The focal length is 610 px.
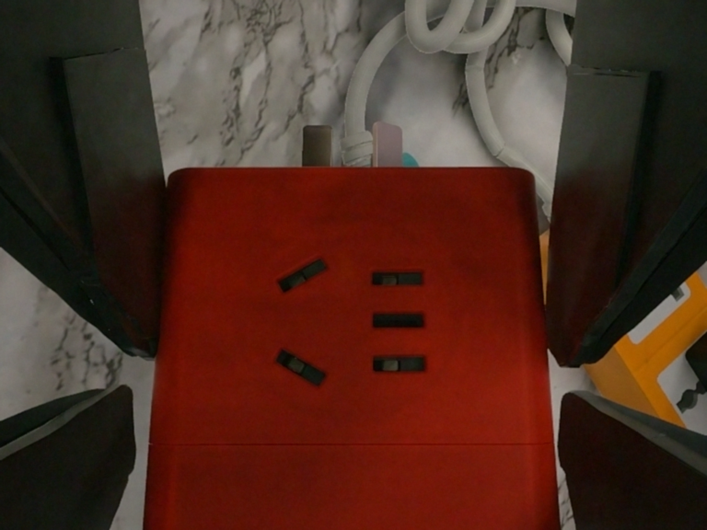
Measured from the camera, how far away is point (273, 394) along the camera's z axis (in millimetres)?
87

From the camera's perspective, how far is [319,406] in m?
0.09

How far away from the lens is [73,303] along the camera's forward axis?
78 millimetres

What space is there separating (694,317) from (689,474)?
203mm

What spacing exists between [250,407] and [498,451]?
0.115ft

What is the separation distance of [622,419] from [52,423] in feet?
0.26

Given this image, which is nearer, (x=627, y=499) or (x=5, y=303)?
(x=627, y=499)

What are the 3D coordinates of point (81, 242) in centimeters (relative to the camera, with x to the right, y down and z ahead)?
(-3.1, -0.3, 6.9)

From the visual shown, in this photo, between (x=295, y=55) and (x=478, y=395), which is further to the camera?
(x=295, y=55)

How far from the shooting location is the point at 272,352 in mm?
88

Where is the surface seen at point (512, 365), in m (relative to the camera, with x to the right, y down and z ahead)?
(0.023, 0.014, 0.088)

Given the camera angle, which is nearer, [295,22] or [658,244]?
[658,244]

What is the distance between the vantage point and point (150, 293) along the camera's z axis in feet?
0.29

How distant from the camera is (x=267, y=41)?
232 millimetres

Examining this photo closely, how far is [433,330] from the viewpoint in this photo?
3.50 inches

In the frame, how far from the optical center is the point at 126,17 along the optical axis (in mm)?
84

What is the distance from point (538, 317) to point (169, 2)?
0.633 feet

